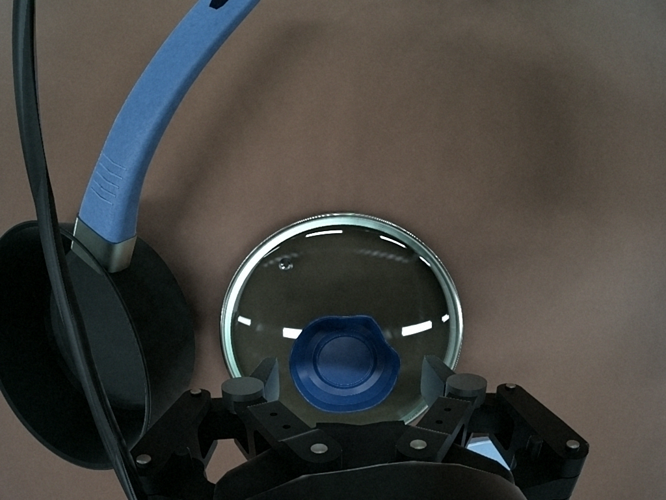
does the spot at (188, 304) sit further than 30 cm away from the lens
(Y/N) N
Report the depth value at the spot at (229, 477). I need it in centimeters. around 7.2 cm
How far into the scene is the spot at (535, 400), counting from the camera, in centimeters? around 10.4 cm
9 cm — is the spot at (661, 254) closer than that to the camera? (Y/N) N
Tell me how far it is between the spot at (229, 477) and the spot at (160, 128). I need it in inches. around 5.6 in
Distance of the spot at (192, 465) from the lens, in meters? around 0.080 m
